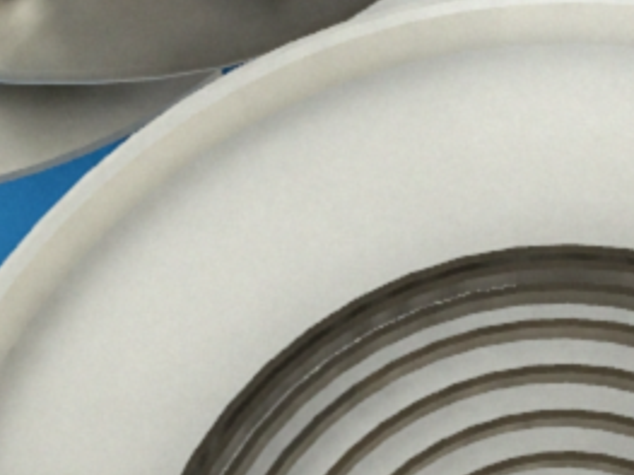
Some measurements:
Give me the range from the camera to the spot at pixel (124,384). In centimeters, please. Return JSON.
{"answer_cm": 13.8}

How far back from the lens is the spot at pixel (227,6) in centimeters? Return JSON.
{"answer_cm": 13.4}

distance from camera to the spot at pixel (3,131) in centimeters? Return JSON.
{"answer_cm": 14.4}

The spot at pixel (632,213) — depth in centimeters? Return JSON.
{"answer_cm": 13.9}

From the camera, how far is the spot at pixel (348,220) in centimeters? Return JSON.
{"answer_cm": 14.0}

